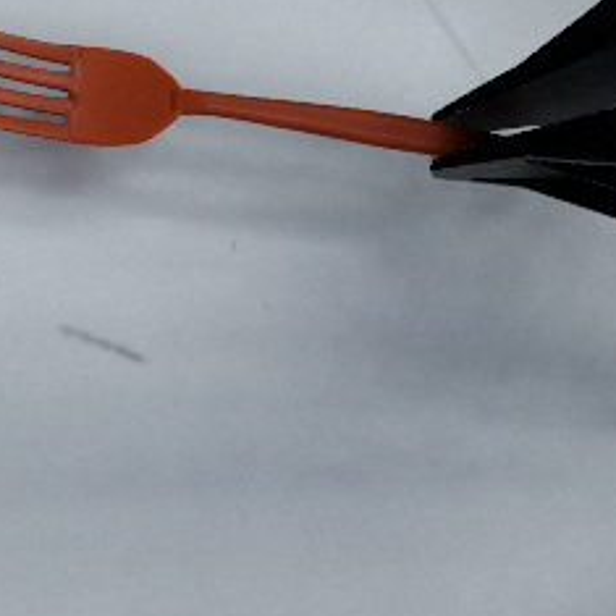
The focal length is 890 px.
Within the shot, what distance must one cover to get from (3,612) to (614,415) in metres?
0.206

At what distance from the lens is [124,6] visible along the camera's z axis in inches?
10.77

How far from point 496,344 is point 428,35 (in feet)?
0.378

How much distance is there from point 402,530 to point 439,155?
0.118 meters

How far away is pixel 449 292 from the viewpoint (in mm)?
304

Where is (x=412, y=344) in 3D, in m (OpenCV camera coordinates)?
(0.035, 0.012, 0.296)

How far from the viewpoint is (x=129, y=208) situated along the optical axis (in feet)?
0.877

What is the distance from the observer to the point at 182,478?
0.866 ft

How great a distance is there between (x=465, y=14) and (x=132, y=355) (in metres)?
0.174

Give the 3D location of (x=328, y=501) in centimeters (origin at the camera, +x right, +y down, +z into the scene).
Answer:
(0.8, 5.8, 27.9)

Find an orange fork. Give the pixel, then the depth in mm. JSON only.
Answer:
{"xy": [114, 103], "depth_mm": 239}

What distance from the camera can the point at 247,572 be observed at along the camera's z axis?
268 millimetres

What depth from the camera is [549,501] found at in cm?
30.8

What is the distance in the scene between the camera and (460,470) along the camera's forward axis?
0.297 meters

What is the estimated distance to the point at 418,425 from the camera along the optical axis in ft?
0.962
